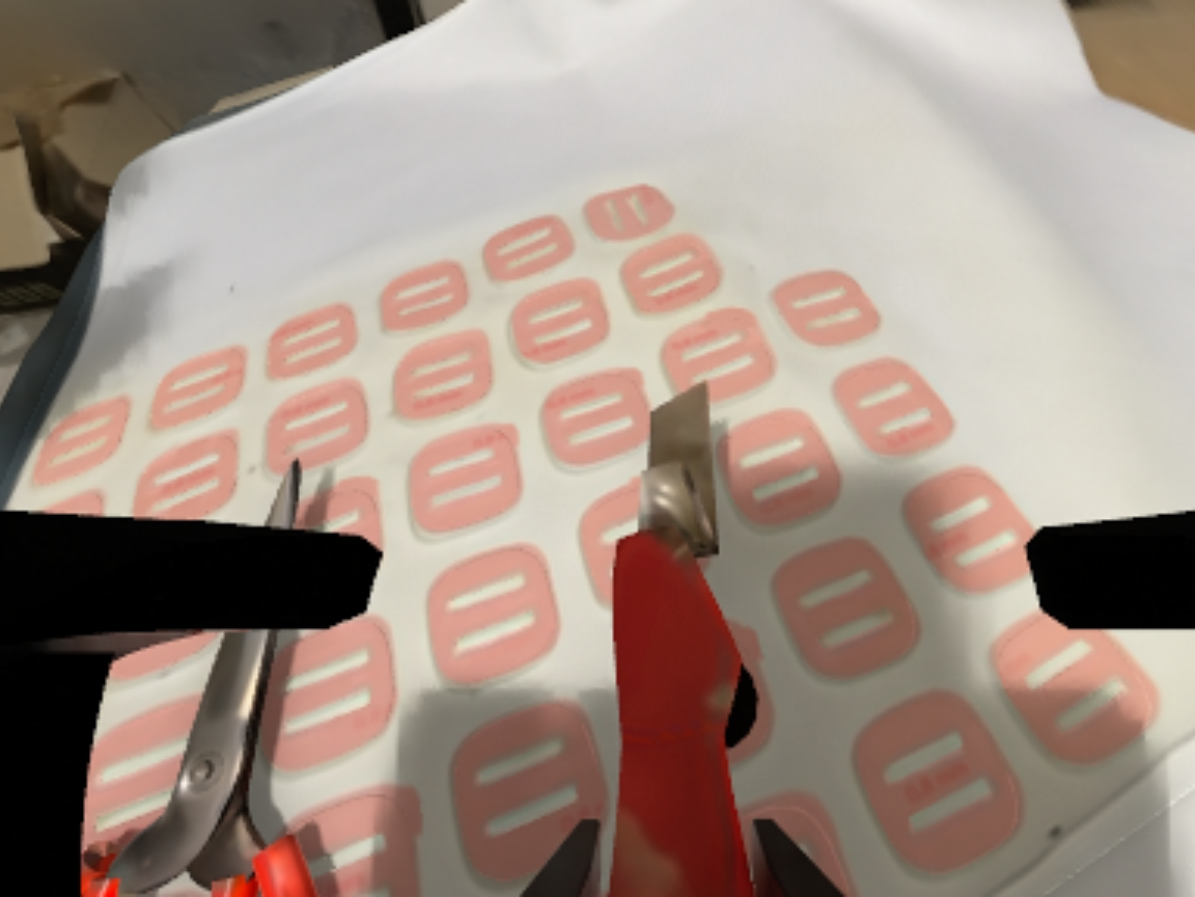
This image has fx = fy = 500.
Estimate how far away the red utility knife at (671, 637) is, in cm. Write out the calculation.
True size ≈ 2.4 cm
Edge pixels: (613, 637), (733, 639)
Apparent size = √((733 − 613)² + (639 − 637)²) = 120 px
Depth = focal length × true size ÷ apparent size = 500 × 2.4 ÷ 120 = 10.0 cm
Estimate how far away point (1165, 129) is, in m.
0.269
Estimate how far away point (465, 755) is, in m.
0.145
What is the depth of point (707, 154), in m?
0.266
